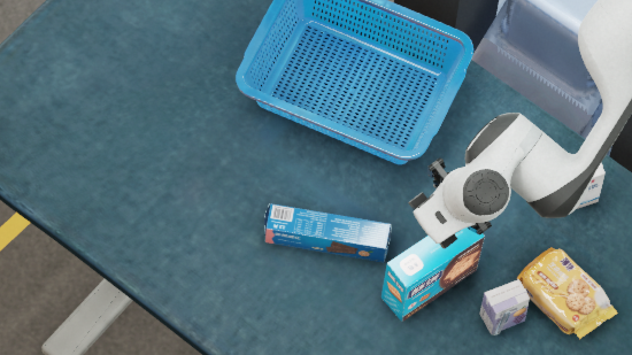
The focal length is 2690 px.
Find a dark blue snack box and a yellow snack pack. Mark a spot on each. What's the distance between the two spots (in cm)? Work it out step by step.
Dark blue snack box: pixel (351, 245), depth: about 446.0 cm
Yellow snack pack: pixel (553, 271), depth: about 444.0 cm
Difference across the image: about 33.6 cm
Depth difference = 446.0 - 444.0 = 2.0 cm
Distance = sqrt(difference across the image^2 + depth difference^2) = sqrt(33.6^2 + 2.0^2) = 33.7 cm
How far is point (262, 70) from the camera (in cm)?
461.5
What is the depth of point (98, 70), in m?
4.66
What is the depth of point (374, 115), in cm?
462.0
